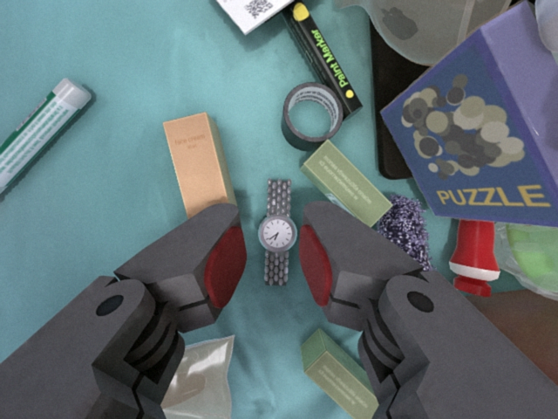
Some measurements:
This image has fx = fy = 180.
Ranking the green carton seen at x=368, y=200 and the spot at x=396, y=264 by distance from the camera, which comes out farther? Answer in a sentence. When the green carton seen at x=368, y=200 and the spot at x=396, y=264 are compared by camera distance, the farther is the green carton seen at x=368, y=200.
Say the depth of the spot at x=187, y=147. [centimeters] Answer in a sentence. The z-distance from the camera to the spot at x=187, y=147 is 10.7 cm.
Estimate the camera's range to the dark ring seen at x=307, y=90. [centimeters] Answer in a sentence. The dark ring seen at x=307, y=90 appears at a camera distance of 11.4 cm.
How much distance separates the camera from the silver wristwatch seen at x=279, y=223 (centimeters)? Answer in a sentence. The camera sees the silver wristwatch seen at x=279, y=223 at a depth of 12.0 cm.
